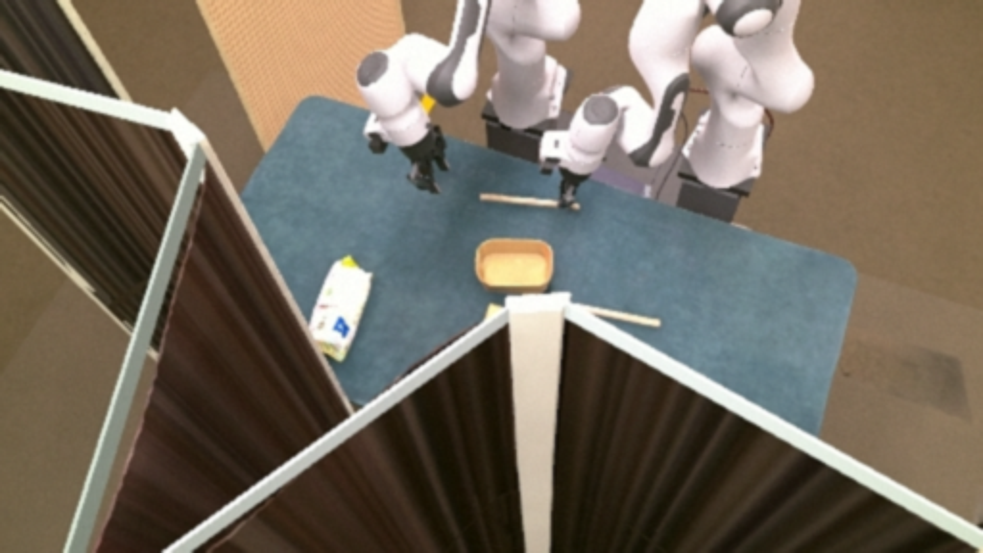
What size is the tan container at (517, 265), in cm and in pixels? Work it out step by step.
Physical size ≈ 17.0 cm
Opposite edges: (476, 266), (552, 266)
Size in pixels = 552 - 476 = 76 px
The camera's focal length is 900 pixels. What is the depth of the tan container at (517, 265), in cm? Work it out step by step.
Depth = focal length × physical size / size in pixels = 900 × 17.0 / 76 = 201.3 cm
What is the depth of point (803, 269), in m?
1.993
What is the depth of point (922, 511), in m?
0.769
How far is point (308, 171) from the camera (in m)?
2.168
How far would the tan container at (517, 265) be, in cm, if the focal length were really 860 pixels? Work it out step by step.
Depth = focal length × physical size / size in pixels = 860 × 17.0 / 76 = 192.4 cm
